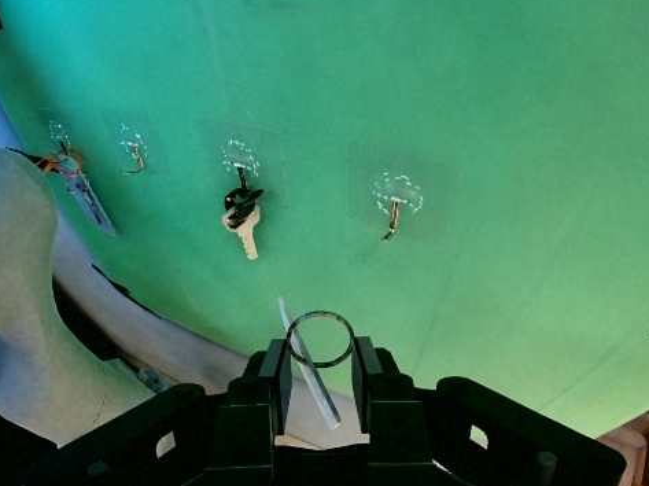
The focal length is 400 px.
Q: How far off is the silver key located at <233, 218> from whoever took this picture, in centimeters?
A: 25.3 centimeters
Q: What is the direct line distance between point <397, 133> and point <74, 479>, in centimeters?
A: 17.2 centimeters
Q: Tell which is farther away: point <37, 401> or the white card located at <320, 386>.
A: point <37, 401>
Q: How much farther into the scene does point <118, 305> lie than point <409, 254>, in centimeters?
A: 41.1 centimeters
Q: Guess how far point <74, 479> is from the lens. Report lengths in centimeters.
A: 6.1 centimeters
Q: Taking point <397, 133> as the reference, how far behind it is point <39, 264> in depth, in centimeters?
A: 7.0 centimeters
